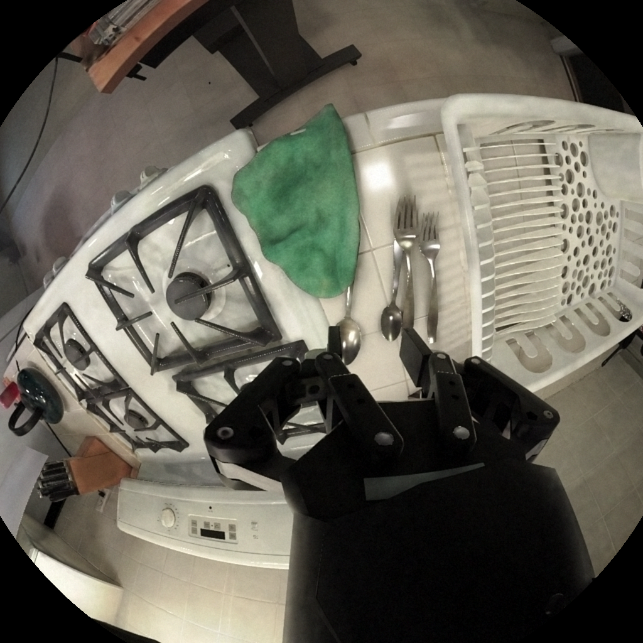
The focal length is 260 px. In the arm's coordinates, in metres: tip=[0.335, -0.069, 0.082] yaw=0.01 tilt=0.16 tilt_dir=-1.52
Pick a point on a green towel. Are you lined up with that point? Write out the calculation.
Green towel: pixel (283, 194)
Spot straight below the gripper: (351, 271)
Error right in the picture: about -0.074 m
Error up in the picture: about 0.082 m
Picture right, in the arm's axes = (cos(yaw), sin(yaw)) = (cos(0.01), sin(0.01)) = (1.000, 0.010)
Picture up, in the arm's axes = (-sin(yaw), cos(yaw)) = (-0.010, 1.000)
Move = error right * picture right + error up * picture up = -0.074 * (1.000, 0.010) + 0.082 * (-0.010, 1.000) = (-0.075, 0.081) m
Target = tip + move = (0.335, -0.069) + (-0.075, 0.081) = (0.260, 0.012) m
Length of the move = sqrt((-0.075)^2 + 0.081^2) = 0.110 m
Lined up (within 0.02 m)? 0.110 >= 0.02, so no
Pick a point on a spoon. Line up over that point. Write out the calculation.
Spoon: pixel (395, 323)
Spot straight below the gripper: (351, 271)
Error right in the picture: about 0.065 m
Error up in the picture: about -0.076 m
Picture right, in the arm's axes = (cos(yaw), sin(yaw)) = (cos(0.01), sin(0.01)) = (1.000, 0.010)
Picture up, in the arm's axes = (-sin(yaw), cos(yaw)) = (-0.010, 1.000)
Move = error right * picture right + error up * picture up = 0.065 * (1.000, 0.010) + (-0.076) * (-0.010, 1.000) = (0.066, -0.075) m
Target = tip + move = (0.335, -0.069) + (0.066, -0.075) = (0.401, -0.144) m
Length of the move = sqrt(0.066^2 + (-0.075)^2) = 0.100 m
Lined up before moving (within 0.02 m)? 0.100 >= 0.02, so no
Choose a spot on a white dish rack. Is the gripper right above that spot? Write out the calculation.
White dish rack: pixel (463, 112)
Spot straight below the gripper: (351, 271)
Error right in the picture: about 0.064 m
Error up in the picture: about 0.160 m
Picture right, in the arm's axes = (cos(yaw), sin(yaw)) = (cos(0.01), sin(0.01)) = (1.000, 0.010)
Picture up, in the arm's axes = (-sin(yaw), cos(yaw)) = (-0.010, 1.000)
Move = error right * picture right + error up * picture up = 0.064 * (1.000, 0.010) + 0.160 * (-0.010, 1.000) = (0.062, 0.161) m
Target = tip + move = (0.335, -0.069) + (0.062, 0.161) = (0.397, 0.092) m
Length of the move = sqrt(0.062^2 + 0.161^2) = 0.173 m
Lined up (within 0.02 m)? 0.173 >= 0.02, so no
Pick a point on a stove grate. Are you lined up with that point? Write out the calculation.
Stove grate: pixel (208, 198)
Spot straight below the gripper: (351, 271)
Error right in the picture: about -0.161 m
Error up in the picture: about 0.084 m
Picture right, in the arm's axes = (cos(yaw), sin(yaw)) = (cos(0.01), sin(0.01)) = (1.000, 0.010)
Picture up, in the arm's axes = (-sin(yaw), cos(yaw)) = (-0.010, 1.000)
Move = error right * picture right + error up * picture up = -0.161 * (1.000, 0.010) + 0.084 * (-0.010, 1.000) = (-0.162, 0.082) m
Target = tip + move = (0.335, -0.069) + (-0.162, 0.082) = (0.173, 0.013) m
Length of the move = sqrt((-0.162)^2 + 0.082^2) = 0.182 m
Lined up (within 0.02 m)? 0.182 >= 0.02, so no
